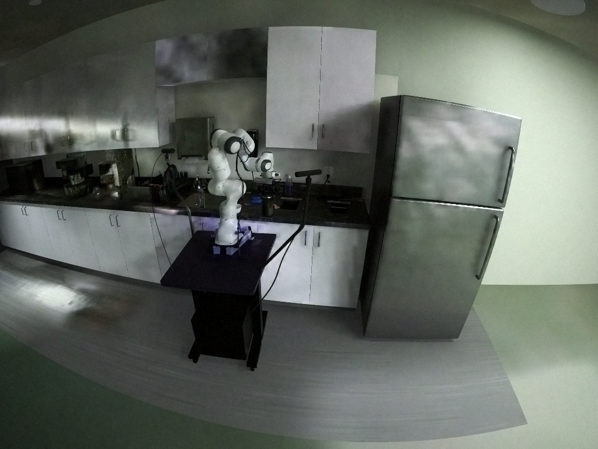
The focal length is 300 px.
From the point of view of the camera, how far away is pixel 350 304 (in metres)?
2.369

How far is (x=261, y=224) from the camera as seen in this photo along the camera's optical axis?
2171mm

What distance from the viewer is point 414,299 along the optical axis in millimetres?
1934

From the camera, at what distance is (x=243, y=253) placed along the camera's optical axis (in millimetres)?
1841

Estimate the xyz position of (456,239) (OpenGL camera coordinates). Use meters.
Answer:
(1.020, -0.100, -1.722)

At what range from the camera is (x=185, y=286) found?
1.514 metres

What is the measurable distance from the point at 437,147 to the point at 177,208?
6.346 ft

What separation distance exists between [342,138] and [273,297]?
1399mm

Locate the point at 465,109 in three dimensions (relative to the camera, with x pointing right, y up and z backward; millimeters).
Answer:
(944, 652, -1410)

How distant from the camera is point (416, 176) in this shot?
160.6cm

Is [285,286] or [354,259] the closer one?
[354,259]

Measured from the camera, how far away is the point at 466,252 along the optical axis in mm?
1746

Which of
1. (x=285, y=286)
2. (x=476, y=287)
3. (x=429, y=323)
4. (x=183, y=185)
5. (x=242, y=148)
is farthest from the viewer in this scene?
(x=183, y=185)

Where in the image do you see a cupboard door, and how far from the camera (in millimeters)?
[331,255], 2204 millimeters

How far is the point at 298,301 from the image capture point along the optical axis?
2.417 metres

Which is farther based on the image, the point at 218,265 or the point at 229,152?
the point at 218,265

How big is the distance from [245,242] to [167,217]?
783 mm

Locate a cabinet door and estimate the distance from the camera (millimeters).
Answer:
[354,93], 1974 millimeters

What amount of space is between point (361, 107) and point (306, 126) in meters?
0.432
